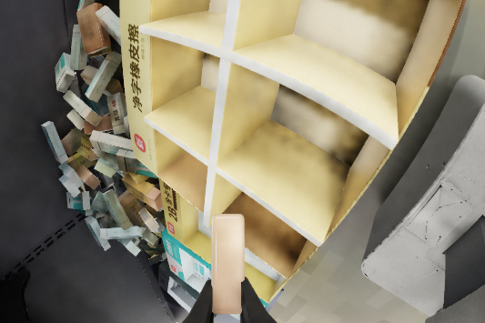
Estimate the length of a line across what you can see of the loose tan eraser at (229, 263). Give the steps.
Real size ≈ 1.6 cm
Edge pixels: (211, 263), (244, 263)
Size in pixels = 244 - 211 = 33 px
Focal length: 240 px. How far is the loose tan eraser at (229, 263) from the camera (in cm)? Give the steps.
Distance = focal length · real size / size in pixels = 240 · 1.6 / 33 = 11.6 cm
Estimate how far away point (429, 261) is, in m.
0.359
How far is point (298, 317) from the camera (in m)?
1.349
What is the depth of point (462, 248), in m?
0.270
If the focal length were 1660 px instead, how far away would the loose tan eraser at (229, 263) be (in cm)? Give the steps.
Distance = focal length · real size / size in pixels = 1660 · 1.6 / 33 = 80.5 cm
